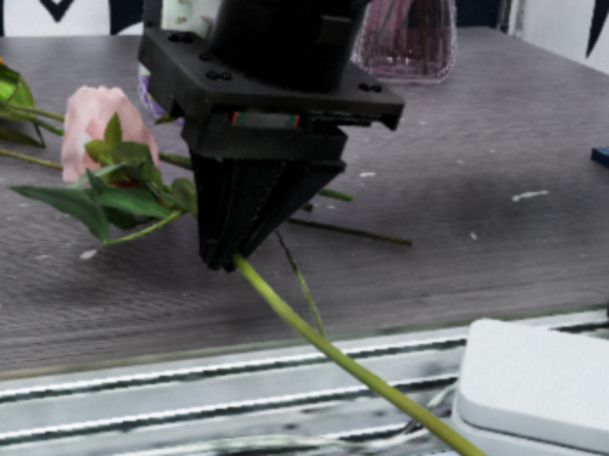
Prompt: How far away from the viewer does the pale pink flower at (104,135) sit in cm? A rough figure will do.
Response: Around 52cm.

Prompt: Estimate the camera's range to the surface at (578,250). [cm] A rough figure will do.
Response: About 57cm.

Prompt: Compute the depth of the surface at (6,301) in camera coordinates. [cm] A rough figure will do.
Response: 47cm from the camera.

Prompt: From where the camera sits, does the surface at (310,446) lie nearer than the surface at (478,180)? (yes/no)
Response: Yes.

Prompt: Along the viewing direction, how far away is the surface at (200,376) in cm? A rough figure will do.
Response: It's roughly 43cm from the lens.

